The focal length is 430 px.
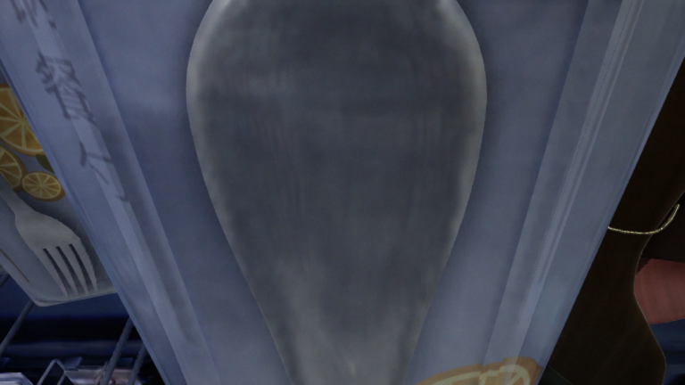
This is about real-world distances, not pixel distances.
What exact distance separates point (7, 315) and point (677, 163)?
2.772 ft

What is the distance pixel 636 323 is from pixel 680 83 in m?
0.091

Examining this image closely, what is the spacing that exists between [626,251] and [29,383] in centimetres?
83.3

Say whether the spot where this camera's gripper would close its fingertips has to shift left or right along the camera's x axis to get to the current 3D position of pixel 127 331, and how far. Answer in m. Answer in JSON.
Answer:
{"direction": "left", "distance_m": 0.162}

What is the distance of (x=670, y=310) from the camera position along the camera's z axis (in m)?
0.249

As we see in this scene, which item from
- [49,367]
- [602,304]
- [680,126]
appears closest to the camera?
[680,126]

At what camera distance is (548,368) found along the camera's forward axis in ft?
0.259

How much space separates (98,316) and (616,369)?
2.299ft

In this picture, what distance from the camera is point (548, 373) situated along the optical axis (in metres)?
0.077

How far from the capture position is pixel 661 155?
110 millimetres

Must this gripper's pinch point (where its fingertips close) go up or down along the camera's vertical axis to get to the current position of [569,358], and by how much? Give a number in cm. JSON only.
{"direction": "down", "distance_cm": 3.0}

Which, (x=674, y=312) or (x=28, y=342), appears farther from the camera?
(x=28, y=342)

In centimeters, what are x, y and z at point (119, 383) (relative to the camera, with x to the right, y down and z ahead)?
(-34.3, 29.3, 65.6)

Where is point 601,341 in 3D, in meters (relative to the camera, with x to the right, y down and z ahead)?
(0.098, 0.056, 0.161)

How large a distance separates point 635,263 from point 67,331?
0.796 metres

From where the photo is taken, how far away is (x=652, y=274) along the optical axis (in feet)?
0.825

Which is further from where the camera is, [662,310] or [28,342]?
[28,342]

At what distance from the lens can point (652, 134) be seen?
0.107 m

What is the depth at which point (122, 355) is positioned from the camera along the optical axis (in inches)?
28.79

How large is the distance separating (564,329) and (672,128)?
0.088 metres

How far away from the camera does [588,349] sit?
0.167m

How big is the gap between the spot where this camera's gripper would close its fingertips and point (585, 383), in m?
0.142

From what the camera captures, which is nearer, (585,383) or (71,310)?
(585,383)

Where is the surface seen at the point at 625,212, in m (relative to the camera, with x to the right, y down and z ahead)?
(0.082, 0.006, 0.123)

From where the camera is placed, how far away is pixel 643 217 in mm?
123

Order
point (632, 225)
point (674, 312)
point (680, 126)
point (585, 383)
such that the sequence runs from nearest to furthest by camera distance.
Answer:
point (680, 126), point (632, 225), point (585, 383), point (674, 312)

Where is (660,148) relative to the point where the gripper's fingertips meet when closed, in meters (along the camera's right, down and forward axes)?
(0.078, -0.049, 0.016)
